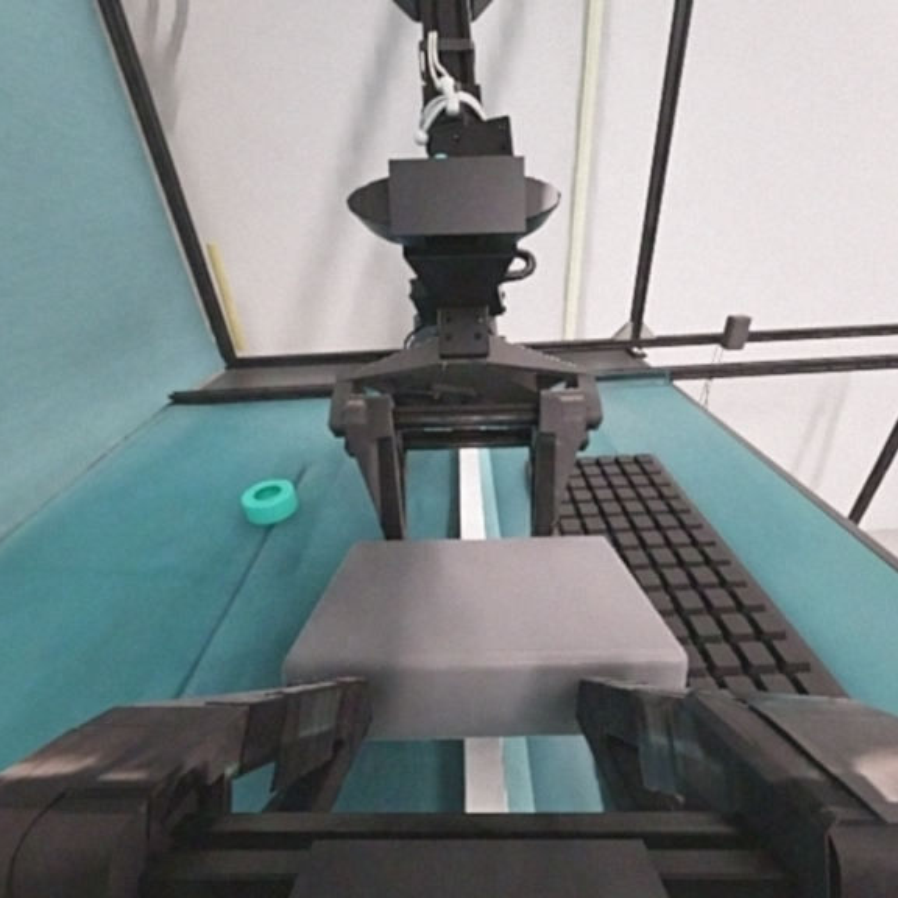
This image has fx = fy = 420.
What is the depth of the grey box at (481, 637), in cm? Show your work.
True size: about 12.6 cm
Opposite edges: (294, 642), (671, 633)
Apparent size = sqrt((671 - 294)^2 + (642 - 633)^2) = 377 px
Distance = focal length * true size / apparent size = 420 * 12.6 / 377 = 14.0 cm
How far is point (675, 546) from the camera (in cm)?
30.8
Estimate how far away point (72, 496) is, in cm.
42.0
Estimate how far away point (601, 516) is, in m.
0.346
